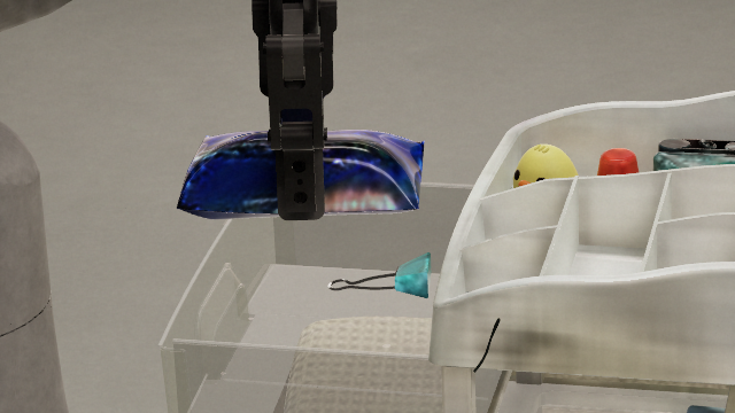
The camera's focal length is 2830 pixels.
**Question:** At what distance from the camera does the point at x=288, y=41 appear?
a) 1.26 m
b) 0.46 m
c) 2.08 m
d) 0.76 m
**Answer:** a

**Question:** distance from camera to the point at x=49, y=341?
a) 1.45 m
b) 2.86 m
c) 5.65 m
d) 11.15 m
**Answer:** a

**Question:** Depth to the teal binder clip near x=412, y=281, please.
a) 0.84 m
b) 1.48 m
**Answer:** b

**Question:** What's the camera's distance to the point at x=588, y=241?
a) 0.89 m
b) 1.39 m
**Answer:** b

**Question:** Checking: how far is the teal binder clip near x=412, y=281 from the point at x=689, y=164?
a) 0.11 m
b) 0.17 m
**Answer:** b

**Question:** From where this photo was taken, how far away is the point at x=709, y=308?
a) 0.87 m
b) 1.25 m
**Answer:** b

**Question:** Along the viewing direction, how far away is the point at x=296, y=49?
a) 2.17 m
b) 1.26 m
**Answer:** b

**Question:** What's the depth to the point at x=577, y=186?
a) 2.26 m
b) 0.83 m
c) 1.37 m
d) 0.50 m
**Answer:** c

